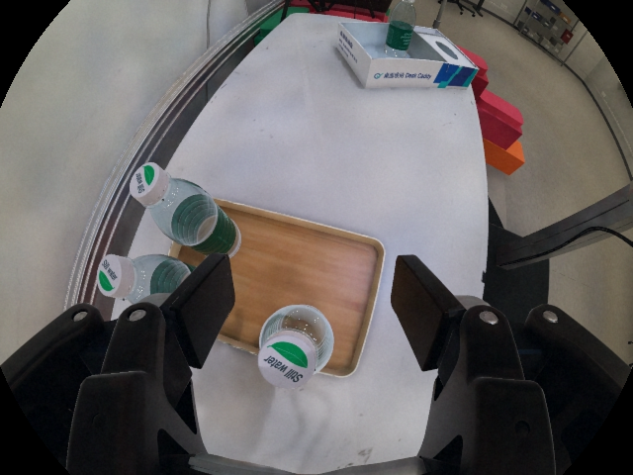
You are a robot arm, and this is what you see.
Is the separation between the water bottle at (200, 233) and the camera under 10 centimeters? no
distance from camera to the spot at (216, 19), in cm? It's about 48.1 centimeters away.
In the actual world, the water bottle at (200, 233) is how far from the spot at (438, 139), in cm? That's roughly 43.4 centimeters.
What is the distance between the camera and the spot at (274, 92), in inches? It's roughly 16.4 inches from the lens.
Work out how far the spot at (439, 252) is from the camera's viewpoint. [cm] The spot at (439, 252) sits about 32.6 centimeters away.
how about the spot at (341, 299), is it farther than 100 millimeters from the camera yes
